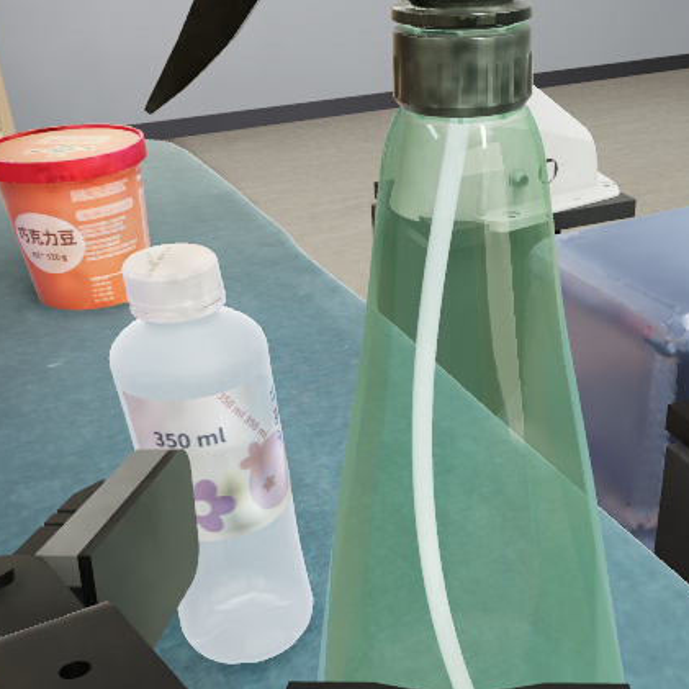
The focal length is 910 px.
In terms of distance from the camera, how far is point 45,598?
0.10m

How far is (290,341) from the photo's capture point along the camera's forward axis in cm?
65.9

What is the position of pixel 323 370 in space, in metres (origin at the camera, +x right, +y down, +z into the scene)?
(-0.013, 0.018, 0.615)

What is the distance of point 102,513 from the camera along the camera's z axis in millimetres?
119

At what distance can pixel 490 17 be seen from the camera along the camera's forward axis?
17.4 cm

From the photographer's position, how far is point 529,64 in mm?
185

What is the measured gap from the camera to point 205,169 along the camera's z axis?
107.5 cm

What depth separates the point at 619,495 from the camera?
68.0cm

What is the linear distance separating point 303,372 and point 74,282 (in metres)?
0.21

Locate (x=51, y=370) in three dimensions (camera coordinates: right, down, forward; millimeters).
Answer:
(-195, 19, 643)

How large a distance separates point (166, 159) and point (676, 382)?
0.72 meters

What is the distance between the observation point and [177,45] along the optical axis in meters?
0.19

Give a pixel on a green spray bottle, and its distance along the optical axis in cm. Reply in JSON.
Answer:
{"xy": [457, 423], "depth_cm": 19.9}
